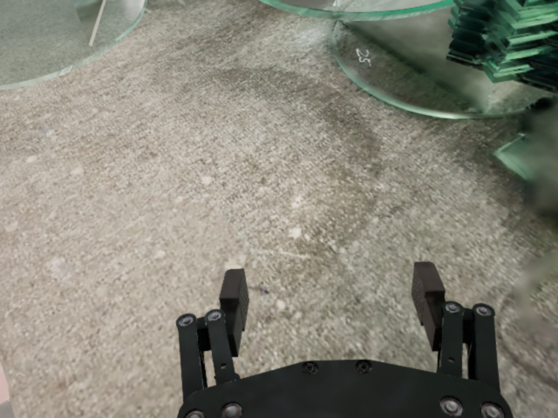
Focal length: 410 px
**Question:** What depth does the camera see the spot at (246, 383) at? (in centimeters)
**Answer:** 12.2 cm.

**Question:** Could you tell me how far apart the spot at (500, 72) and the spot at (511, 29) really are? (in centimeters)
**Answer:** 3.9 cm.

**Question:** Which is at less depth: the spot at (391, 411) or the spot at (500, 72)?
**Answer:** The spot at (391, 411).

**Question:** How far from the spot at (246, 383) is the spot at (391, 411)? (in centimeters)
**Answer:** 4.2 cm.

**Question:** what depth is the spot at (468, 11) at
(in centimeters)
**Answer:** 31.0 cm.

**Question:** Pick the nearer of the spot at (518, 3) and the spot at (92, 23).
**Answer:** The spot at (518, 3).

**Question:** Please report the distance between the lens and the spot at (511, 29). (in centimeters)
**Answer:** 28.4 cm.

